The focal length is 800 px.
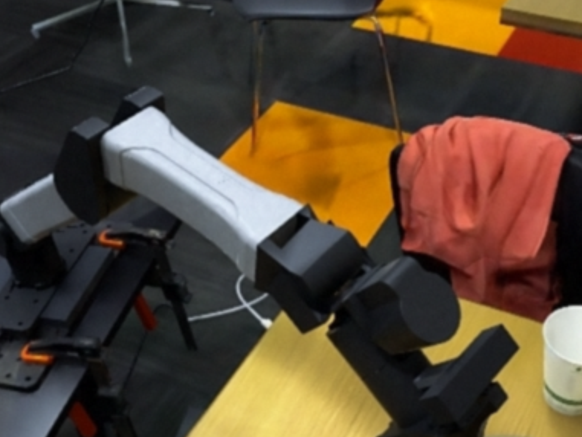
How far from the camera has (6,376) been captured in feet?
3.275

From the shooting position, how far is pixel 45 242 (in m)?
1.054

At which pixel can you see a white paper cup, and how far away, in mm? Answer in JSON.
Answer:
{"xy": [575, 375], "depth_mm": 840}

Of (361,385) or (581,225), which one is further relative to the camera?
(581,225)

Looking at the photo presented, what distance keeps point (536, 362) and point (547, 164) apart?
0.333 metres

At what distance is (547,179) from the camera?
3.794 ft

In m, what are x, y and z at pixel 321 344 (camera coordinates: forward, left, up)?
(1.023, -0.041, -0.163)

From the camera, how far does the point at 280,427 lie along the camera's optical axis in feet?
3.045

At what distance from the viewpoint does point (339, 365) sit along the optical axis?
0.992 m

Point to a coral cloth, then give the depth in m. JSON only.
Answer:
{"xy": [512, 174], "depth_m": 1.176}

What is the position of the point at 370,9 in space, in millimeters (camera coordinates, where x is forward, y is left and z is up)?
(2307, -231, 587)

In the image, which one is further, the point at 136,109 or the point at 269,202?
the point at 136,109

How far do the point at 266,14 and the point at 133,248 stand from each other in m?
1.263

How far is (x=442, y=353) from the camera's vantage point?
0.990 m

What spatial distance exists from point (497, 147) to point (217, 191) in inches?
24.20

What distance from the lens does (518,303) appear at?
50.63 inches

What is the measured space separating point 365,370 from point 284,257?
0.115 meters

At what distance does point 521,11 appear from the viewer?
167.9 cm
